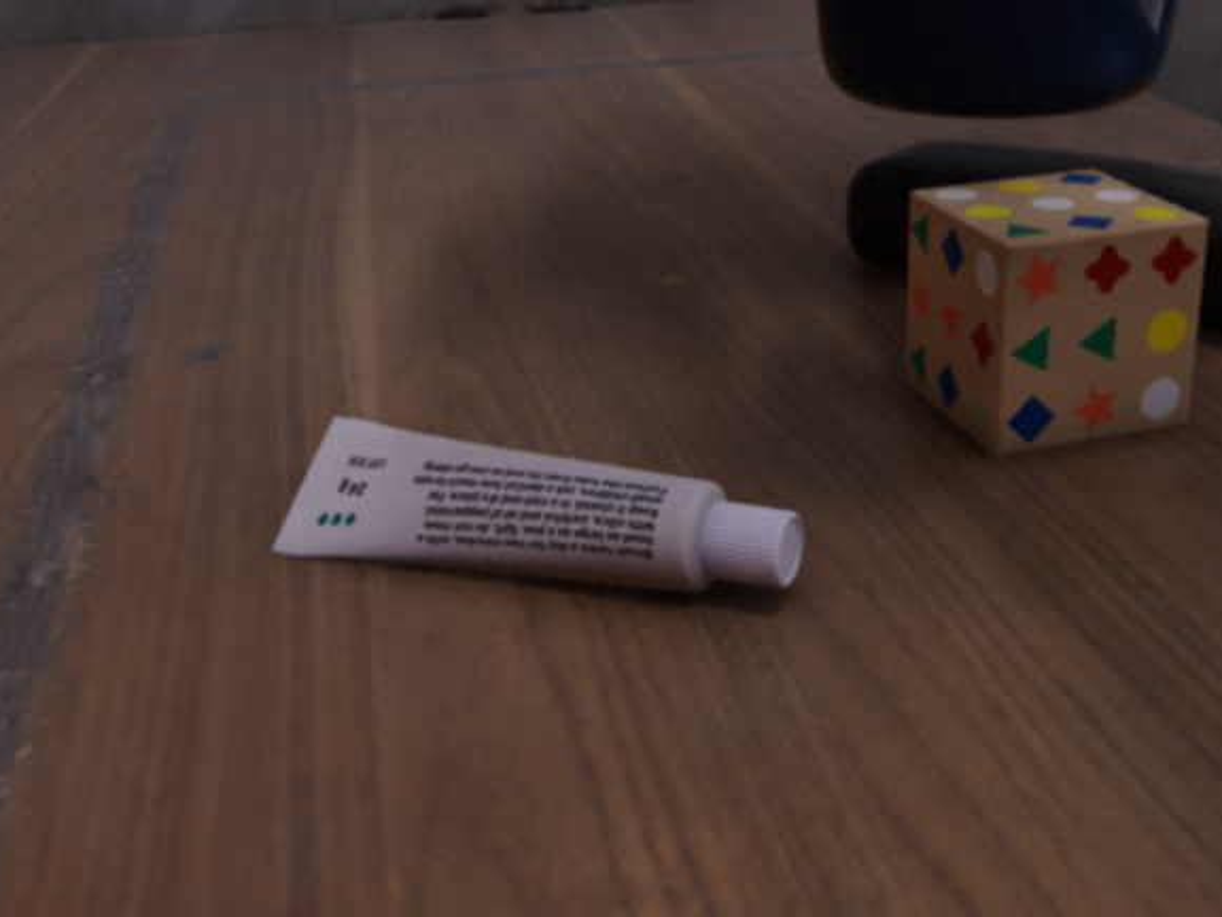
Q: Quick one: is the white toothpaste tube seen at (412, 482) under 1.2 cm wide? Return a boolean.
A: False
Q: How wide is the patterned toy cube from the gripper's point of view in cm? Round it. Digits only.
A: 8
